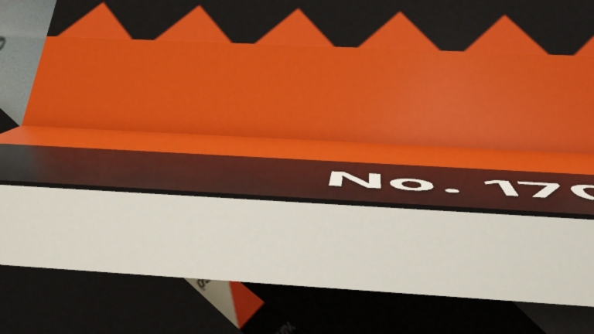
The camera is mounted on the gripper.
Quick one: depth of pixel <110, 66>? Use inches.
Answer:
5.8 inches.
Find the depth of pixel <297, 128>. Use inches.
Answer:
5.5 inches.
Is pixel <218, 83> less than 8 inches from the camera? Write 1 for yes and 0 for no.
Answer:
1
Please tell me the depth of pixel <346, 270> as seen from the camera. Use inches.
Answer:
4.0 inches.
